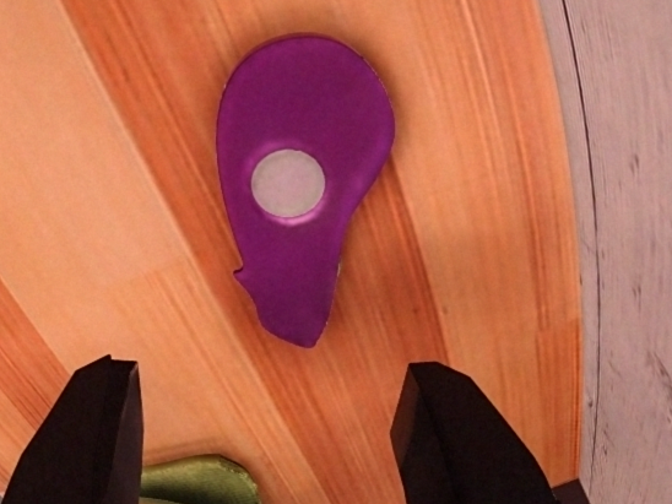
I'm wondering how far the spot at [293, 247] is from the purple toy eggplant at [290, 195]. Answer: ~0.015 m
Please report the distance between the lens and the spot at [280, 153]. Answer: Estimated at 0.132 m.
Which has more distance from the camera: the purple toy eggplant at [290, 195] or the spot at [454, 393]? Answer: The purple toy eggplant at [290, 195] is further.
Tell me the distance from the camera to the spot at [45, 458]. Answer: I'd say 0.072 m.
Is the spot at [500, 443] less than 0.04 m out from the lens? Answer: No
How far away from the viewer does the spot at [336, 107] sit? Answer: About 0.128 m.
